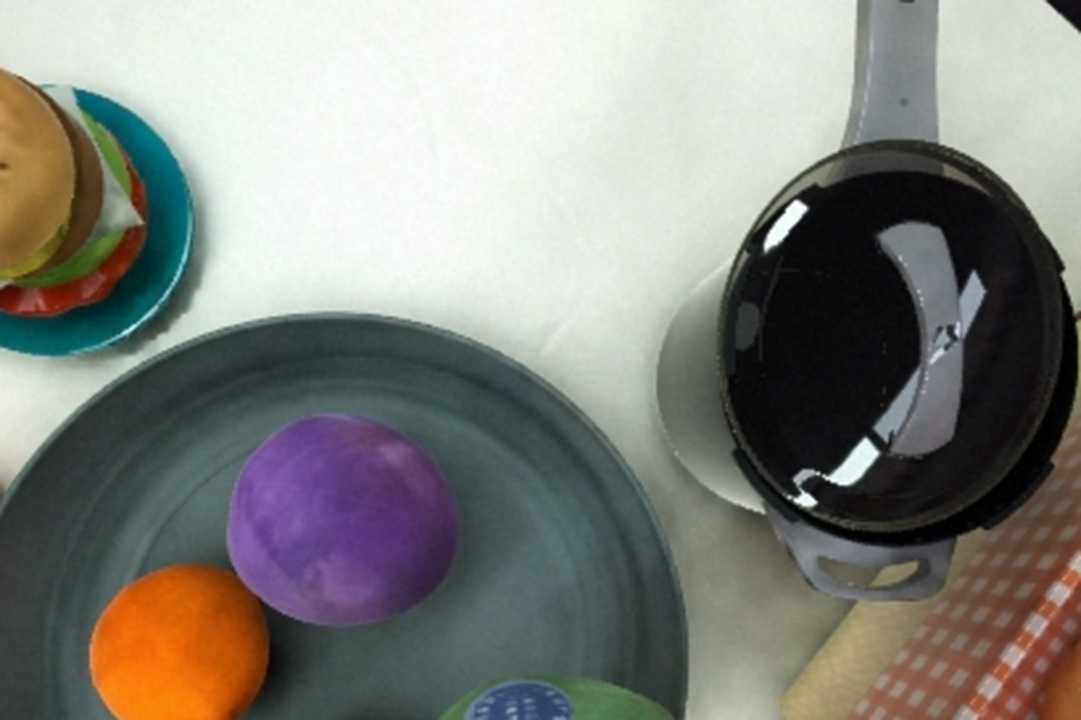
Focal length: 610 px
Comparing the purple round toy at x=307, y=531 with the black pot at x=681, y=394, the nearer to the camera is the purple round toy.
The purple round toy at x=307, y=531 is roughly 0.07 meters across.
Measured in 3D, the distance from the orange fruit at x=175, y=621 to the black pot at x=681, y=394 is 0.18 meters.
